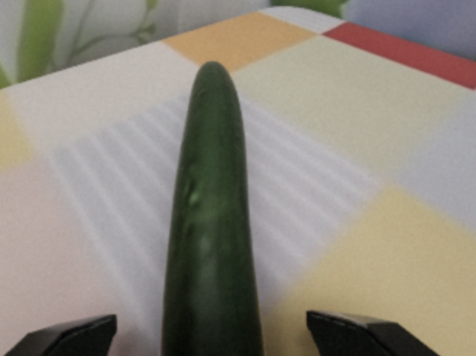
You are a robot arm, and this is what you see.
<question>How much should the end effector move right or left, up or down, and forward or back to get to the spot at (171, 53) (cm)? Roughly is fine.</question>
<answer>Left: 4 centimetres; up: 16 centimetres; forward: 16 centimetres</answer>
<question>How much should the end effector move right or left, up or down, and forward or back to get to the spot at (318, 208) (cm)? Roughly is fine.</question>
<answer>Right: 5 centimetres; up: 3 centimetres; forward: 5 centimetres</answer>
